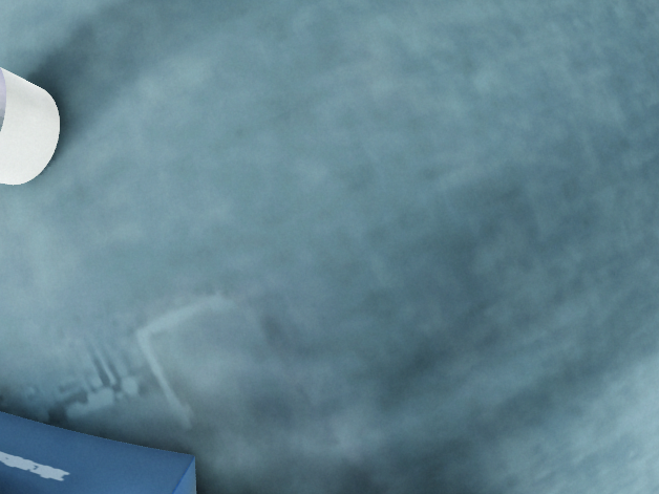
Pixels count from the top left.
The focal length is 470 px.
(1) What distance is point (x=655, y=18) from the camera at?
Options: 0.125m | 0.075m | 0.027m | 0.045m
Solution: 0.125m
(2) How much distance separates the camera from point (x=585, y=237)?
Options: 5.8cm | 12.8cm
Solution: 12.8cm
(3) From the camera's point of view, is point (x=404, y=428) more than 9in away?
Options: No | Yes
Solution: No
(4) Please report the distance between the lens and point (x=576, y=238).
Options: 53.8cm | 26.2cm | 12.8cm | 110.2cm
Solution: 12.8cm
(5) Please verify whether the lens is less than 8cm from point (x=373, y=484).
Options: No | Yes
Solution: No
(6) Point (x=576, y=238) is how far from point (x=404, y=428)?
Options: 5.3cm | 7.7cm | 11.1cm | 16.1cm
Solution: 7.7cm
